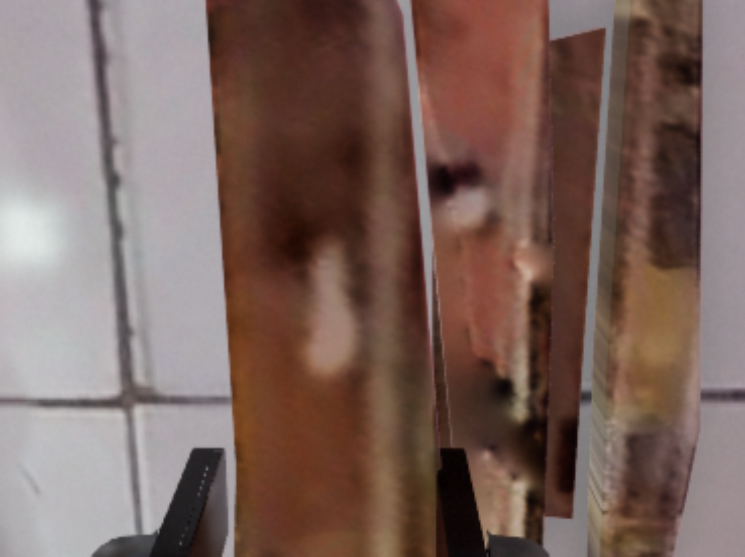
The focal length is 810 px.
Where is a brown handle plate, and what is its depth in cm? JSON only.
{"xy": [332, 227], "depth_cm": 15.2}
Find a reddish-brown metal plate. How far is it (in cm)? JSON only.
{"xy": [487, 152], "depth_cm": 24.9}
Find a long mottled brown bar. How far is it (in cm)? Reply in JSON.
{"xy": [645, 265], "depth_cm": 25.9}
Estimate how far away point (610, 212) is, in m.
0.26
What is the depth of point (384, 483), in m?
0.17
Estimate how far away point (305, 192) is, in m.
0.15
